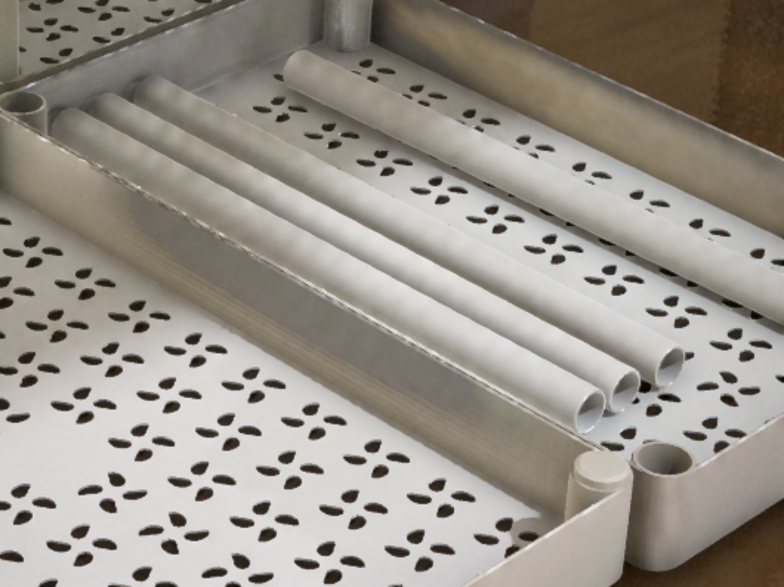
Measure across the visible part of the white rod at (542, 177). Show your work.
True size ≈ 1.6 cm
Endpoints: (530, 203), (549, 164)
Size in the image = √((549 - 530)² + (203 - 164)²) = 43 px
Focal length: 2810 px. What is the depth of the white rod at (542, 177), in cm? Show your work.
Depth = focal length × true size / size in the image = 2810 × 1.6 / 43 = 104.6 cm
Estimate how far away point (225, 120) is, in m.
1.058
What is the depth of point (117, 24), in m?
1.160
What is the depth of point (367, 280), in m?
0.964
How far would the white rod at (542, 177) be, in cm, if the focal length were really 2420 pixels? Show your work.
Depth = focal length × true size / size in the image = 2420 × 1.6 / 43 = 90.0 cm
